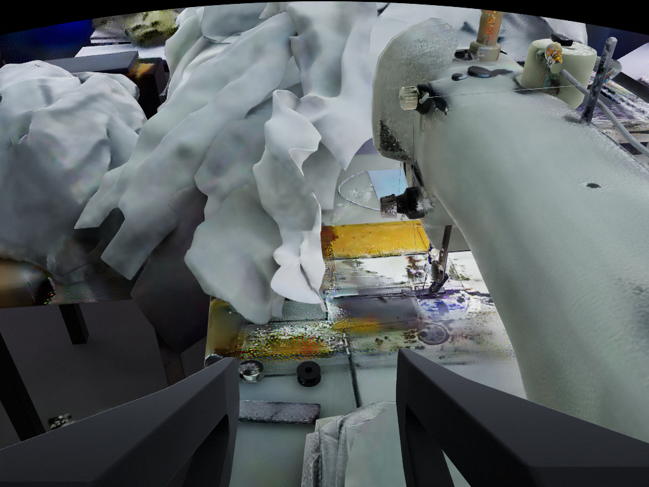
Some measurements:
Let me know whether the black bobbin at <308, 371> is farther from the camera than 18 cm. yep
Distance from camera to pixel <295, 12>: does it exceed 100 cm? nope
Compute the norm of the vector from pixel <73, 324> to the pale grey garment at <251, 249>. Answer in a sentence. The Euclidean distance from pixel <73, 324> to the pale grey garment at <251, 249> measures 107.0 cm.
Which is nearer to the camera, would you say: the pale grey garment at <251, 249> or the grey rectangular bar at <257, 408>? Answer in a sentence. Weighing the pale grey garment at <251, 249> against the grey rectangular bar at <257, 408> for camera distance, the nearer is the grey rectangular bar.
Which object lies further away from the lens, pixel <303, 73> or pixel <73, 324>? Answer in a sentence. Of the pair pixel <303, 73> and pixel <73, 324>, the one farther out is pixel <73, 324>.
